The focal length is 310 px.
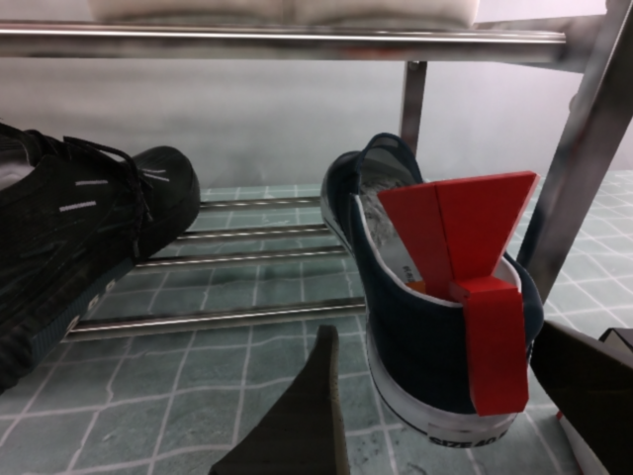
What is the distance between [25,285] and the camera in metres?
0.161

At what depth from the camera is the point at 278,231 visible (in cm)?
27.3

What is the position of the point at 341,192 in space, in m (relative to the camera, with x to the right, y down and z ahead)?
(0.017, -0.029, 0.204)

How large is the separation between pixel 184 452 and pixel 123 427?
52 mm

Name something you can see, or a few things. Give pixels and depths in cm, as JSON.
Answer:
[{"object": "metal shoe rack", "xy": [577, 168], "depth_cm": 12.0}, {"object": "heel guide", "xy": [457, 228], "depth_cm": 9.1}]

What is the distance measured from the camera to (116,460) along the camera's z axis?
0.642ft

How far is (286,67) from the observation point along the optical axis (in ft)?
1.492

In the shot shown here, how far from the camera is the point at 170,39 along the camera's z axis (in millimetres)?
115

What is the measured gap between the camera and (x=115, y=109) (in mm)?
471

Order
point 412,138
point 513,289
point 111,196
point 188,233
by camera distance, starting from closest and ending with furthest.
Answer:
1. point 513,289
2. point 111,196
3. point 188,233
4. point 412,138

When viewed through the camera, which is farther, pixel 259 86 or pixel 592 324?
pixel 259 86

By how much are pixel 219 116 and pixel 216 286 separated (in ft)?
0.933

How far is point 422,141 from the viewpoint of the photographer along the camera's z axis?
0.524 m

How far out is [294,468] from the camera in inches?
1.88

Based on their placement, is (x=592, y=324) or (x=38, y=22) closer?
(x=38, y=22)

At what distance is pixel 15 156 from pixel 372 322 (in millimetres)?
218

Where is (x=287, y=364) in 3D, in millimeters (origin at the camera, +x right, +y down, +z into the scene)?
(-21, 95, 237)

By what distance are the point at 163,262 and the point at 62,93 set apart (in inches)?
15.15
